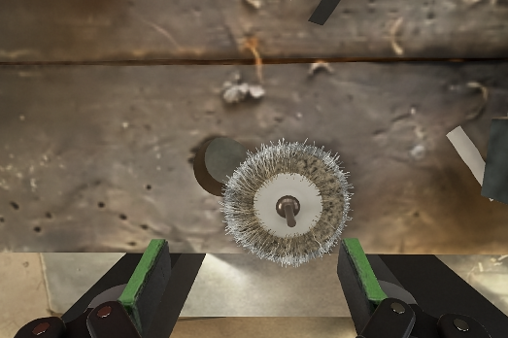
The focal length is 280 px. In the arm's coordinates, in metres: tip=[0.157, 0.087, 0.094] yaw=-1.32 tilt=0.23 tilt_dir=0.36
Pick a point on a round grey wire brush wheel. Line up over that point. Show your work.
Round grey wire brush wheel: at (310, 192)
Spot straight below the gripper: (258, 205)
Offset right in the picture ≈ 0.040 m
Offset up in the picture ≈ 0.010 m
Picture right, in the arm's axes = (cos(yaw), sin(yaw)) = (cos(-1.32), sin(-1.32)) = (0.248, -0.969)
Picture up, in the arm's axes = (-sin(yaw), cos(yaw)) = (0.969, 0.248)
Move = offset right × picture right + offset up × picture up = 0.040 × (0.248, -0.969) + 0.010 × (0.969, 0.248) = (0.020, -0.036) m
New position = tip + move = (0.157, 0.087) + (0.020, -0.036) = (0.177, 0.051) m
Length of the move = √(0.020² + (-0.036)²) = 0.041 m
Lined up before moving (within 0.02 m)? 0.041 ≥ 0.02, so no
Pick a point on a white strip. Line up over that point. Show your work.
White strip: at (476, 159)
Spot straight below the gripper: (258, 205)
Offset right in the picture ≈ 0.167 m
Offset up in the picture ≈ 0.034 m
Picture right, in the arm's axes = (cos(yaw), sin(yaw)) = (cos(-1.32), sin(-1.32)) = (0.248, -0.969)
Picture up, in the arm's axes = (-sin(yaw), cos(yaw)) = (0.969, 0.248)
Move = offset right × picture right + offset up × picture up = 0.167 × (0.248, -0.969) + 0.034 × (0.969, 0.248) = (0.074, -0.153) m
New position = tip + move = (0.157, 0.087) + (0.074, -0.153) = (0.231, -0.066) m
Length of the move = √(0.074² + (-0.153)²) = 0.170 m
Lined up before moving (within 0.02 m)? 0.170 ≥ 0.02, so no
